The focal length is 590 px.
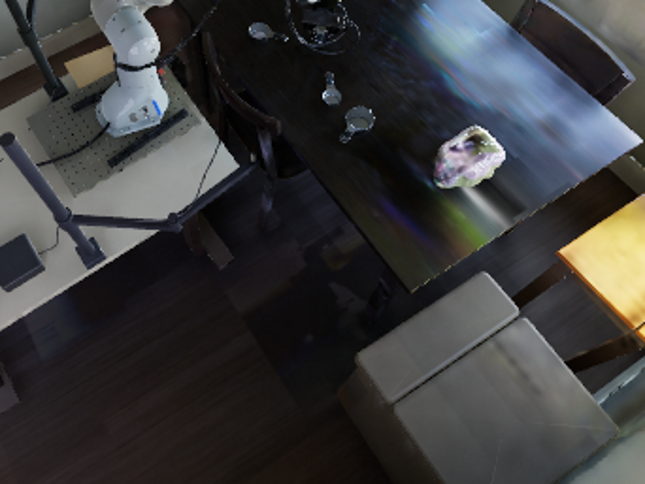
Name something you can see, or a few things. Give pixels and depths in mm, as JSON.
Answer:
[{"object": "chair", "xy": [251, 136], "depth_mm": 2203}, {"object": "flat tan sheet", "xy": [100, 64], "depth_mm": 1791}]

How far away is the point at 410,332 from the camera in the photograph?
176.1 cm

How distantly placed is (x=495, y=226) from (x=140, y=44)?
1132 millimetres

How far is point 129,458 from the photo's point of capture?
2172 mm

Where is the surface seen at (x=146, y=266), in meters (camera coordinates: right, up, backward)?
(-0.757, -0.106, -2.451)

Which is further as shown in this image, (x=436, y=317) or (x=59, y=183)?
(x=436, y=317)

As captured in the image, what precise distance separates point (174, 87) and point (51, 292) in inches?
29.11

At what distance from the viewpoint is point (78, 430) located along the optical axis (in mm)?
2183

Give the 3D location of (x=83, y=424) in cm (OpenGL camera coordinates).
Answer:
(-91.0, -69.7, -219.2)

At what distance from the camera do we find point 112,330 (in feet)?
7.659

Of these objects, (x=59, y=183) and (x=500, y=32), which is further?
(x=500, y=32)

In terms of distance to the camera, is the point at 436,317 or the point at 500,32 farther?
the point at 500,32

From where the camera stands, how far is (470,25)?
2.124 m

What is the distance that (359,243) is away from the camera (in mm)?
2595

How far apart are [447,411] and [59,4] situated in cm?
244.4

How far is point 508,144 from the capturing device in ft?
6.382

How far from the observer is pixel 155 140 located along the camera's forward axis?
1.691 metres

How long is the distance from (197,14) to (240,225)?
3.048 ft
